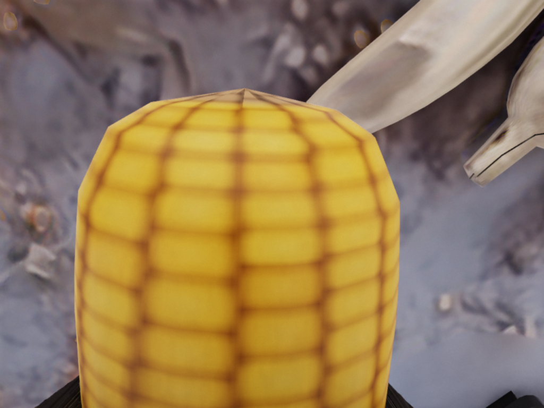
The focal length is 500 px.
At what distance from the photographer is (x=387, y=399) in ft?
0.262

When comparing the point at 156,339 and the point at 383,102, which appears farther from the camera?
the point at 383,102

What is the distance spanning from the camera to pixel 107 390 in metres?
0.061

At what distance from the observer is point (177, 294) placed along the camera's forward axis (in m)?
0.054

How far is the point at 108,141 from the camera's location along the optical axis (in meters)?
0.063

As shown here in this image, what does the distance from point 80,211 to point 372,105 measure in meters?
0.188

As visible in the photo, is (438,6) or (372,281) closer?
(372,281)

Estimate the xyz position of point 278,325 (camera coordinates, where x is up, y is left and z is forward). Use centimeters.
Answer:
(-1.3, -0.1, 5.5)

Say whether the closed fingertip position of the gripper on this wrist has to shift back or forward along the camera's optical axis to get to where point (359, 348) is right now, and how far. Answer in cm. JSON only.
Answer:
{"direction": "back", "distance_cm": 3.7}

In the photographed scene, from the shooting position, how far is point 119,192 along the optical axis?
0.057 metres

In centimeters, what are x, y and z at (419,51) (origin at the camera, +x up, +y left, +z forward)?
(6.7, -6.5, 22.1)

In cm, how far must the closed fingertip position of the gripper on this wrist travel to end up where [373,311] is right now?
4.7

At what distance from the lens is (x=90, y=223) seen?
0.061 metres

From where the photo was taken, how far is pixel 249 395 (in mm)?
56

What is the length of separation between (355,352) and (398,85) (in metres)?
0.186

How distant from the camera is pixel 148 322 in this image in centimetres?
5.6

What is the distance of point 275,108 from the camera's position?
0.062 m

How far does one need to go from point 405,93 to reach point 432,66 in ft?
0.053

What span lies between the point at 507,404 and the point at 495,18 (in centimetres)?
23.6

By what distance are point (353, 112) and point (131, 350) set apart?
0.194 meters

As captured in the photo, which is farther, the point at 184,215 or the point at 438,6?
the point at 438,6

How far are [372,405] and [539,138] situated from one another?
221 mm

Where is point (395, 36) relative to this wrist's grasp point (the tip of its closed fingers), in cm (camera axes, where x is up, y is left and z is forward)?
(11.1, -6.2, 12.8)

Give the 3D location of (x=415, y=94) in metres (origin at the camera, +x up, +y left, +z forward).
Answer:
(0.050, -0.065, 0.228)
